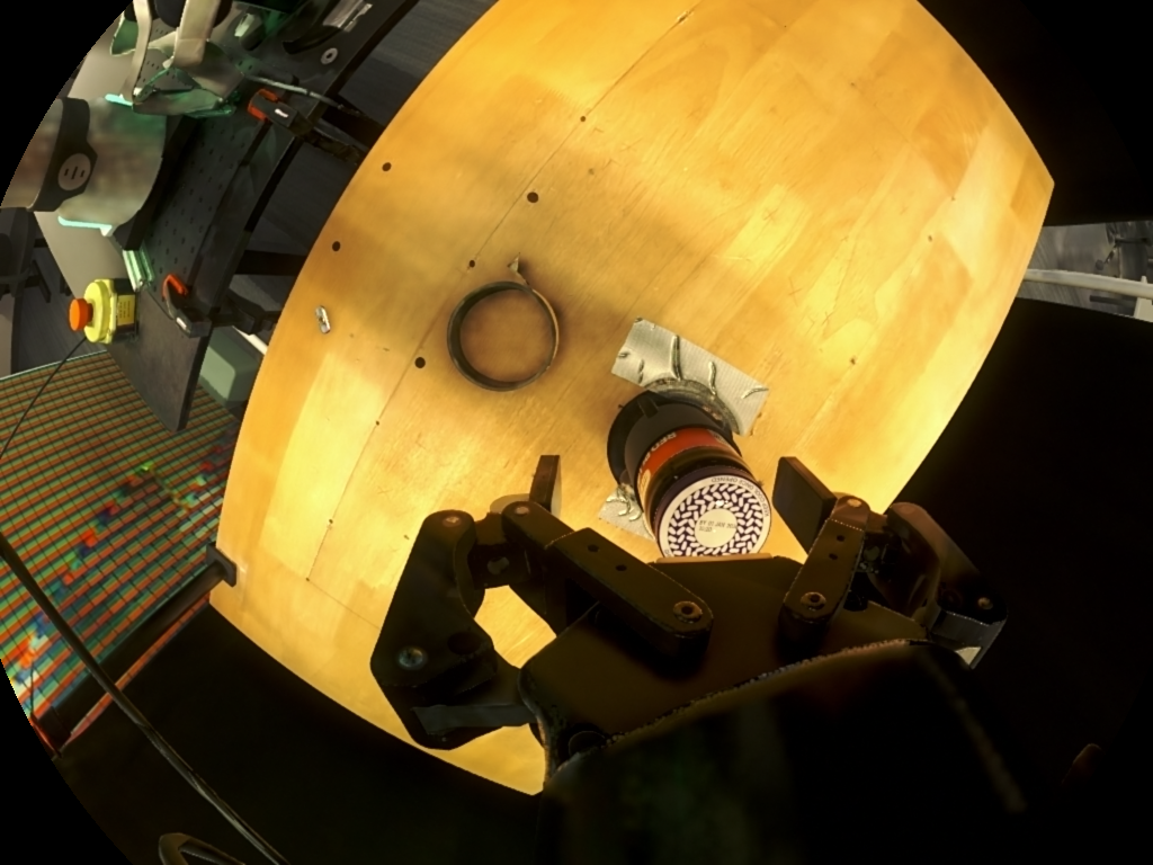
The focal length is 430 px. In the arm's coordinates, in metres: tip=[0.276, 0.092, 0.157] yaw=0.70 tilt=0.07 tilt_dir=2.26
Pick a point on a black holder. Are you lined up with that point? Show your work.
Black holder: pixel (658, 411)
Spot straight below the gripper: (630, 388)
Gap right in the picture: about 0.020 m
Gap up in the picture: about -0.013 m
Picture right, in the arm's axes = (cos(yaw), sin(yaw)) = (cos(0.70), sin(0.70)) = (0.765, 0.644)
Picture up, in the arm's axes = (-sin(yaw), cos(yaw)) = (-0.644, 0.765)
Move = gap right * picture right + gap up * picture up = 0.020 * (0.765, 0.644) + (-0.013) * (-0.644, 0.765) = (0.024, 0.003) m
Goal = tip + move = (0.276, 0.092) + (0.024, 0.003) = (0.300, 0.095) m
Length of the move = sqrt(0.024^2 + 0.003^2) = 0.024 m
Lined up (within 0.02 m)? 0.024 >= 0.02, so no
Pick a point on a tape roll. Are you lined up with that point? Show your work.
Tape roll: pixel (453, 340)
Spot straight below the gripper: (630, 388)
Gap right in the picture: about -0.134 m
Gap up in the picture: about 0.041 m
Picture right, in the arm's axes = (cos(yaw), sin(yaw)) = (cos(0.70), sin(0.70)) = (0.765, 0.644)
Picture up, in the arm's axes = (-sin(yaw), cos(yaw)) = (-0.644, 0.765)
Move = gap right * picture right + gap up * picture up = -0.134 * (0.765, 0.644) + 0.041 * (-0.644, 0.765) = (-0.129, -0.055) m
Goal = tip + move = (0.276, 0.092) + (-0.129, -0.055) = (0.147, 0.037) m
Length of the move = sqrt((-0.129)^2 + (-0.055)^2) = 0.140 m
Lined up (within 0.02 m)? 0.140 >= 0.02, so no
